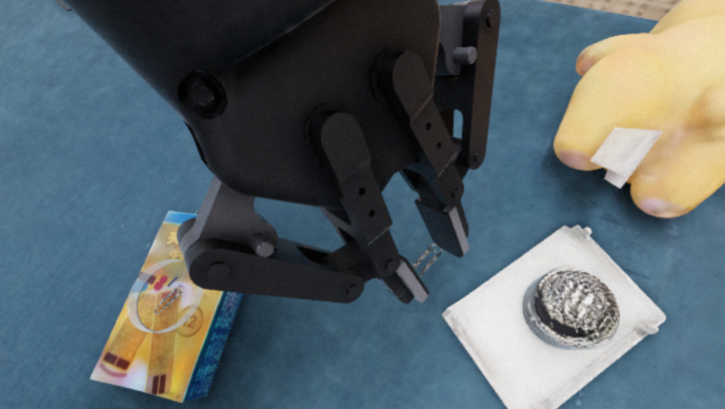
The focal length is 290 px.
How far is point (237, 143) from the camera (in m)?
0.07
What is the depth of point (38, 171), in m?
0.35
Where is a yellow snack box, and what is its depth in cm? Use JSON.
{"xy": [147, 366], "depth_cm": 22.4}
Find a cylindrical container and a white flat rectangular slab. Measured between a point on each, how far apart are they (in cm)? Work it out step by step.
Cylindrical container: pixel (525, 304), depth ≈ 22.0 cm
White flat rectangular slab: pixel (494, 311), depth ≈ 23.4 cm
Difference across the image ≈ 2.1 cm
Depth difference = 23.4 - 22.0 = 1.4 cm
Straight-line distance = √(difference across the image² + depth difference²) = √(2.1² + 1.4²) = 2.5 cm
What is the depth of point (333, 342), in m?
0.24
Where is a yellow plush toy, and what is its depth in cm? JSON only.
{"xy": [682, 140], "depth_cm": 19.2}
